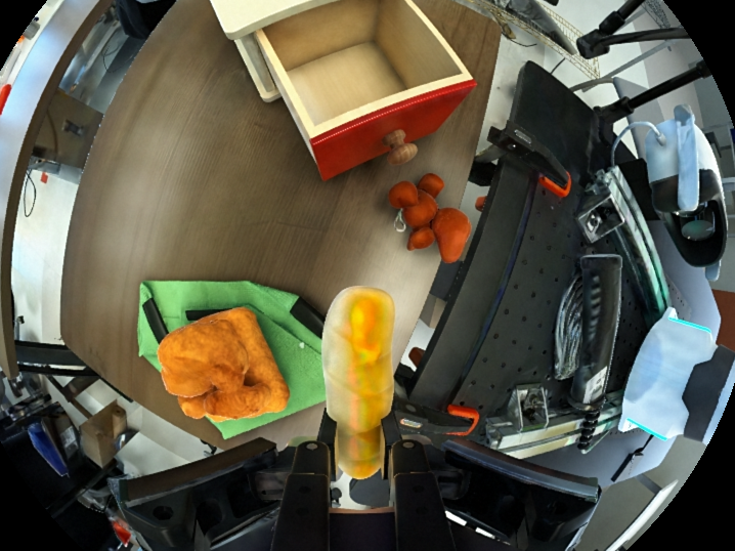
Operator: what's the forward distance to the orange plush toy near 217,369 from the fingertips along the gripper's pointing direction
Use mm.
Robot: about 50 mm
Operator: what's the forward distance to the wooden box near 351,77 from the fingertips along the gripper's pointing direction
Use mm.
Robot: about 65 mm
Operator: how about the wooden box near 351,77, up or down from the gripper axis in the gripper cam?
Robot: up
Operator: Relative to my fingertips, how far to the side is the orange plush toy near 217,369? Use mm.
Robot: left 103 mm
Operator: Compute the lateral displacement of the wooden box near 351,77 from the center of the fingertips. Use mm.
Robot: left 5 mm
